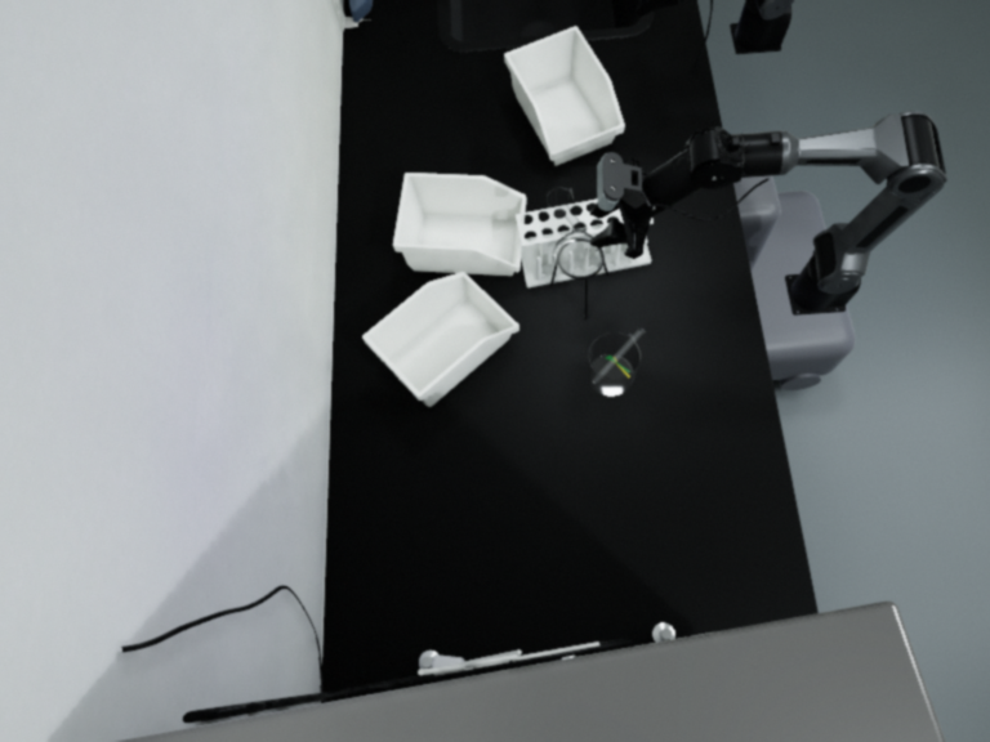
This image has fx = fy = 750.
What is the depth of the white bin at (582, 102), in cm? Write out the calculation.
True size ≈ 23.6 cm
Edges: (543, 38), (589, 152)
Apparent size = √((589 − 543)² + (152 − 38)²) = 123 px
Distance = focal length × true size / apparent size = 750 × 23.6 / 123 = 143.9 cm
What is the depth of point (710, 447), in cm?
127.3
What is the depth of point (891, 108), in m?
2.344
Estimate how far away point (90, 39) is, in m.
0.658
